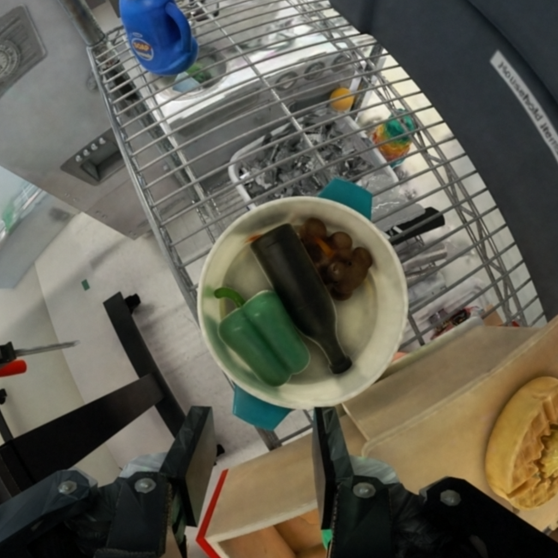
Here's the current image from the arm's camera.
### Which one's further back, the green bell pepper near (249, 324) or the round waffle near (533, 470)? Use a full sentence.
Comparing how far the green bell pepper near (249, 324) and the round waffle near (533, 470) are from the camera, the farther is the green bell pepper.

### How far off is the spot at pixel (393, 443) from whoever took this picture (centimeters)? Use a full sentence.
The spot at pixel (393, 443) lies at roughly 11.8 cm from the camera.

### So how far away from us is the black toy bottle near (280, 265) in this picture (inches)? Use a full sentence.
The black toy bottle near (280, 265) lies at roughly 7.7 in from the camera.

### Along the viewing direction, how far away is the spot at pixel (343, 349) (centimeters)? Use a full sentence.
The camera sees the spot at pixel (343, 349) at a depth of 22.7 cm.

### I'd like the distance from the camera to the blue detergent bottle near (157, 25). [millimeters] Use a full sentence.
Looking through the camera, the blue detergent bottle near (157, 25) is about 189 mm away.

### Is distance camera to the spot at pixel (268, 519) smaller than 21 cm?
yep

